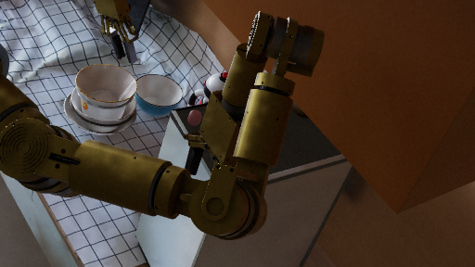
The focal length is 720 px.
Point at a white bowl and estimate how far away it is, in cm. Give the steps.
Position in the image: (119, 86)
Edges: (76, 85), (137, 85)
Size in pixels = 137 - 76 = 61 px
Real size ≈ 15.3 cm
Depth = focal length × real size / size in pixels = 720 × 15.3 / 61 = 180.6 cm
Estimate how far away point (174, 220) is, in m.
1.469
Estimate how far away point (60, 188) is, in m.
1.118
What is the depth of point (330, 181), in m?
1.531
